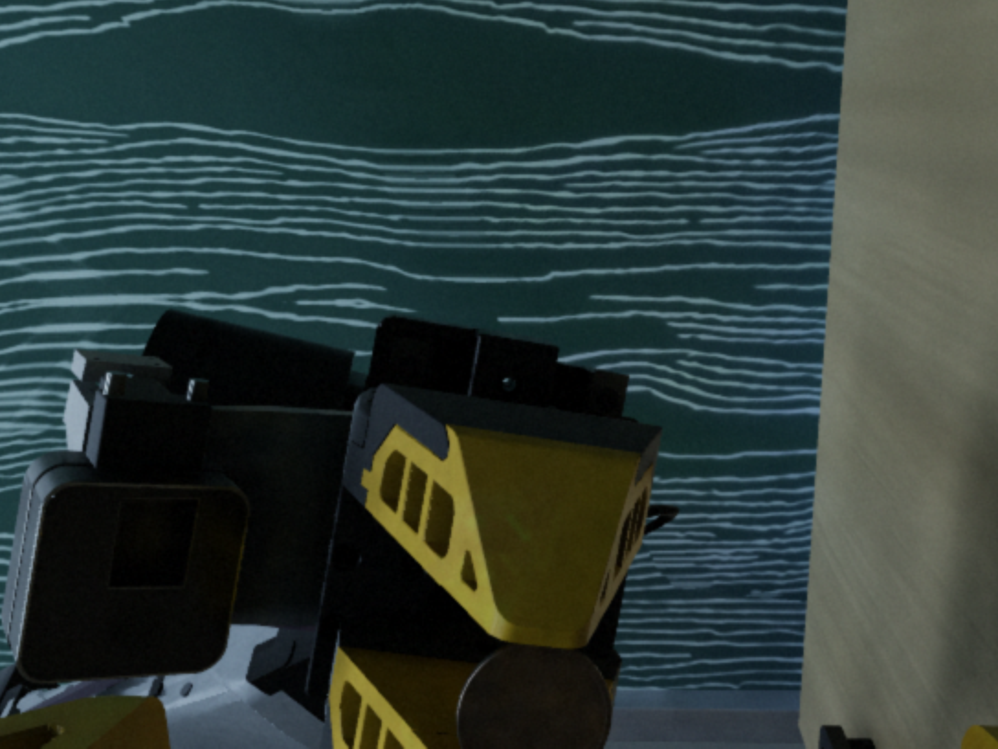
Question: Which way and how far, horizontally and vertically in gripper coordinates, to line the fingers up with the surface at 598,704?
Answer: 0.006 m right / 0.047 m down

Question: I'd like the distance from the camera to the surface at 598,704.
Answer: about 0.162 m

